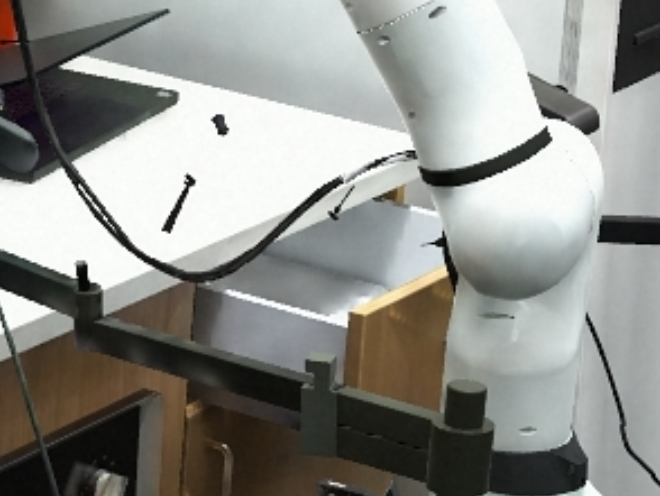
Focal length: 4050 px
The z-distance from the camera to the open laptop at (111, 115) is 4.27m.
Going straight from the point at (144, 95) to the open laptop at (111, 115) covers 0.09m.
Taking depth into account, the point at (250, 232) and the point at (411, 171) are 0.33m apart.
